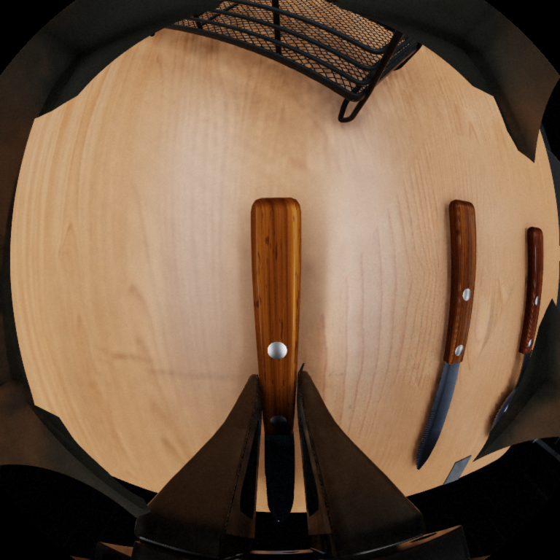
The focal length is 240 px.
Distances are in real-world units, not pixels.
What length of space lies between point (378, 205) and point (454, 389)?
5.42 inches

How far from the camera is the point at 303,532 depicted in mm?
631

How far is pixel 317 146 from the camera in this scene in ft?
0.375

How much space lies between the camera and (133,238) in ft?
0.402

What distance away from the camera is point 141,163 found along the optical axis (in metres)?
0.118

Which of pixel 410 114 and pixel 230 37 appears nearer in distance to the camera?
pixel 230 37

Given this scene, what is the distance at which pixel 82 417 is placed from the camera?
14.1 centimetres

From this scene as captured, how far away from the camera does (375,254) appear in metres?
0.119

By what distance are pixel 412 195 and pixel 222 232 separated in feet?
0.351

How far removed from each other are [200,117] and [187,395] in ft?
0.562

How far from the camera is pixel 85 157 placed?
118 mm

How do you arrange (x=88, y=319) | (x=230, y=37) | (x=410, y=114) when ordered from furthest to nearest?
(x=88, y=319), (x=410, y=114), (x=230, y=37)

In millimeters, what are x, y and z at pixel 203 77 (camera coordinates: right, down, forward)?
(-50, -132, 111)

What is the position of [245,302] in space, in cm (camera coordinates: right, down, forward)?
(-1.8, 1.2, 12.4)

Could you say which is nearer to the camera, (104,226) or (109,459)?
(104,226)

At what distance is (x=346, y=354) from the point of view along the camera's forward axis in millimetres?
125

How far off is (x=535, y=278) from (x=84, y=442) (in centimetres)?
42.8

